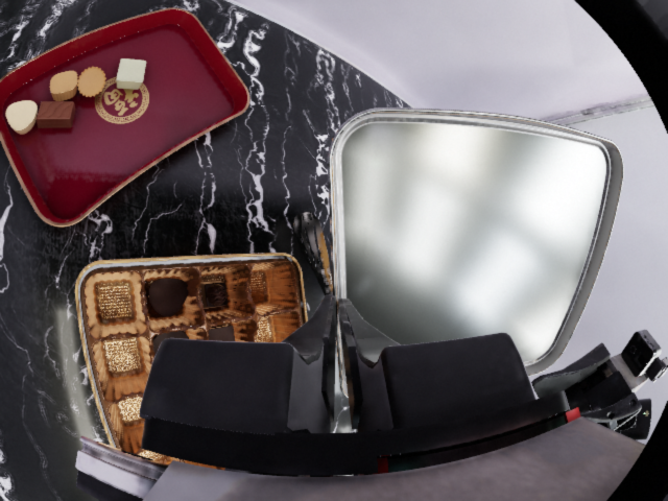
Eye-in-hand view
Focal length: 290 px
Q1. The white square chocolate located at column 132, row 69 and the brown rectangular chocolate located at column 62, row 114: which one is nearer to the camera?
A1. brown rectangular chocolate

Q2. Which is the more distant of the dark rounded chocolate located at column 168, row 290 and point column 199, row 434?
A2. dark rounded chocolate located at column 168, row 290

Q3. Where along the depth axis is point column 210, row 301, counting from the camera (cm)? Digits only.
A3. 21.9

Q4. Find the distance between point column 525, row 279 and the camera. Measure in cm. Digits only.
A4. 15.7

